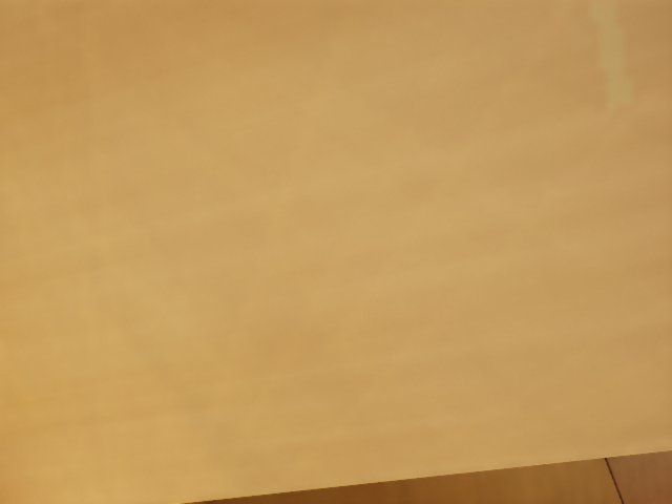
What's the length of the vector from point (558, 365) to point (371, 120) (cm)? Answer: 5.6 cm.
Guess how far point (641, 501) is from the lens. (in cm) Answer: 77.8 cm.
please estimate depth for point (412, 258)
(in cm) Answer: 18.9 cm.
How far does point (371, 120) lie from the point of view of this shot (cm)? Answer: 17.6 cm.
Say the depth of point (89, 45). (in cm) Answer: 18.4 cm.
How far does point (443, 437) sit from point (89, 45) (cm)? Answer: 9.7 cm.
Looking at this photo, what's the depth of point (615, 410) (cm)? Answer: 19.5 cm.
